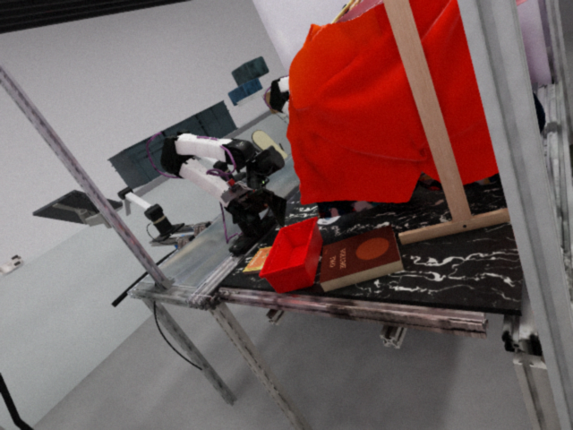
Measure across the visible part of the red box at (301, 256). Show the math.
Real size ≈ 12.7 cm
Edge pixels: (273, 244), (317, 264)
Size in the image = √((317 - 273)² + (264 - 244)²) = 48 px
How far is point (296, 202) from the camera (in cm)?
123.6
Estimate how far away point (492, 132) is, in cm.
26.7
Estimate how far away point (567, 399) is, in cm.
39.4
